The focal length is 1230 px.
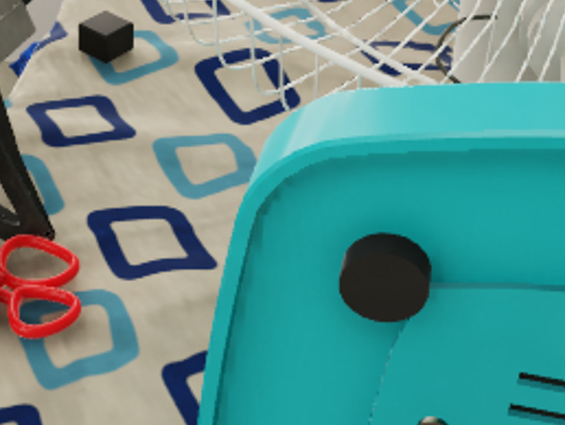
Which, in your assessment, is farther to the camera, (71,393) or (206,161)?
(206,161)

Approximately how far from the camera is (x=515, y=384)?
216mm

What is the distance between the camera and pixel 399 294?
0.204 meters

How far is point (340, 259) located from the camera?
20.9 cm

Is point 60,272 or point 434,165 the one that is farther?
point 60,272

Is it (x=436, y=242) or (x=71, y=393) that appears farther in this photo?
(x=71, y=393)

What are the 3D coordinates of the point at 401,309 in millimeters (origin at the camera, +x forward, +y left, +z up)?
(206, -20, -16)

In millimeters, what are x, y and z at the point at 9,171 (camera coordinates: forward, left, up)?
(489, 109, 16)

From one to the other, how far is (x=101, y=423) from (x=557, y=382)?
0.839 feet

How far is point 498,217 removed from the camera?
19.8 cm

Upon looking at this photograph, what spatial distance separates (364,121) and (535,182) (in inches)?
1.11

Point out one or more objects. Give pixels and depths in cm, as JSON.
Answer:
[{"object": "small black box", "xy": [95, 38], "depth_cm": 63.0}]

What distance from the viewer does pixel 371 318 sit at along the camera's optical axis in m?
0.208

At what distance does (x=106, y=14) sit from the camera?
0.643m

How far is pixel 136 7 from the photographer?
2.272 feet

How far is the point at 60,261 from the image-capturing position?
509 mm

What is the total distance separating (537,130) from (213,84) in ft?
1.493

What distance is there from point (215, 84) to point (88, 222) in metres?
0.132
